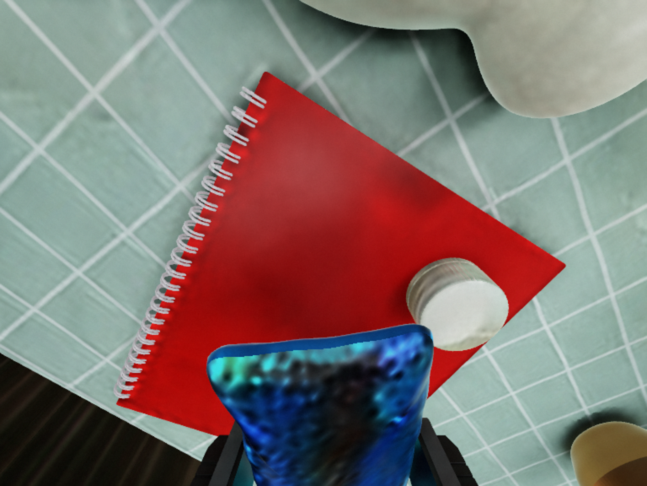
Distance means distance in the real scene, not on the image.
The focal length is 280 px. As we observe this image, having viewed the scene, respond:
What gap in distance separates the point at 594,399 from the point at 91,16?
0.358 meters

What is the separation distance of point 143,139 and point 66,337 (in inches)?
5.11

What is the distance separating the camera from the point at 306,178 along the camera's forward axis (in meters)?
0.120

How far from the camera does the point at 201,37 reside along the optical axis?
0.108 metres

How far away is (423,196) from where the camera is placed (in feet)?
0.410

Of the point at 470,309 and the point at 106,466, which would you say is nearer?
the point at 470,309

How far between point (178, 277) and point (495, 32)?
0.158 meters

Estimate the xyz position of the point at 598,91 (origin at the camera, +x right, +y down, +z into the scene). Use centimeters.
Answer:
(7.4, -4.1, 7.5)

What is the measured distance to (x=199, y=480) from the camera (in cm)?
8.2

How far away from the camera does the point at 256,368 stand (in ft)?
0.217

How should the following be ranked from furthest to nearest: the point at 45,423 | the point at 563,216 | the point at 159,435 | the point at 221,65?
the point at 45,423, the point at 159,435, the point at 563,216, the point at 221,65

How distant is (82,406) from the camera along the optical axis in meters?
0.450

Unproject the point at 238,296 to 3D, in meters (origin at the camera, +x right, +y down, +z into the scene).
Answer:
(-0.043, 0.027, 0.143)

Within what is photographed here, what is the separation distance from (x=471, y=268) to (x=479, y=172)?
46mm

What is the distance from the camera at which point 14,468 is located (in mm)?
361

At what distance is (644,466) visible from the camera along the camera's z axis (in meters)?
0.175

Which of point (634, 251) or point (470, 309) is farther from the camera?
point (634, 251)
